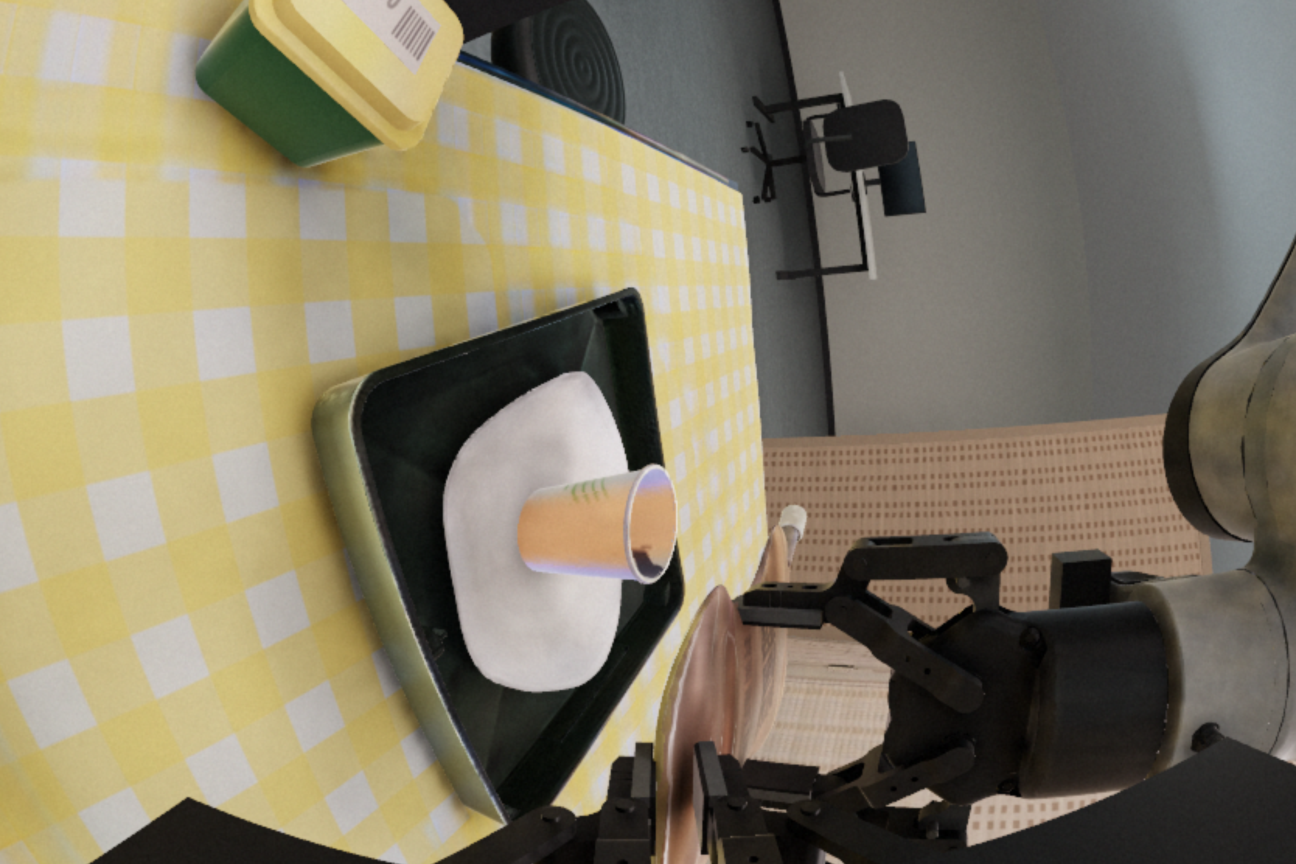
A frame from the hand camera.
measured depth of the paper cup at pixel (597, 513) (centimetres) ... 32.5
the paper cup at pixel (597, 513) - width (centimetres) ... 5.8
